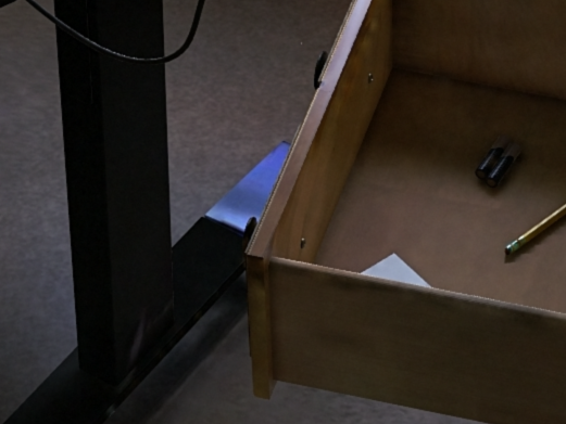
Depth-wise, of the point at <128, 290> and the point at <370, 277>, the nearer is the point at <370, 277>.
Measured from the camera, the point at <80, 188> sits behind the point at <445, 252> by 45 cm.
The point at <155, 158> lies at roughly 285 cm from the camera.
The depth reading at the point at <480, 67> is 248 cm.
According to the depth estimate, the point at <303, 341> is 226 cm from the camera.
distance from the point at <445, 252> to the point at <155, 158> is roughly 55 cm
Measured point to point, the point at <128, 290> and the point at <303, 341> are 68 cm apart.
